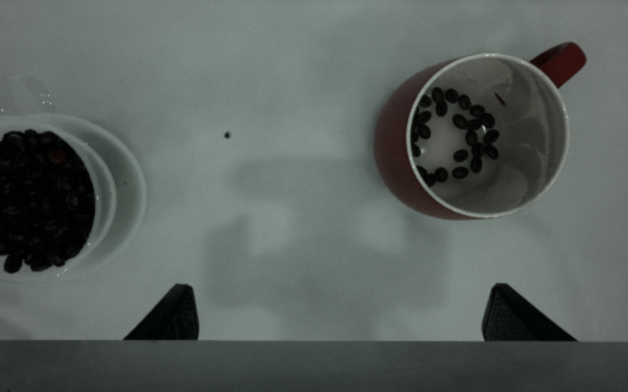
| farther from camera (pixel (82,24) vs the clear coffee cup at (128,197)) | pixel (82,24) |
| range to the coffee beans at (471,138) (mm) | 281 |
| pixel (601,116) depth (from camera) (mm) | 295 |
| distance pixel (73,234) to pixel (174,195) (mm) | 71 |
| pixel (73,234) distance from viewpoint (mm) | 242 |
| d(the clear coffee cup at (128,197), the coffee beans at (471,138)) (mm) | 212 |
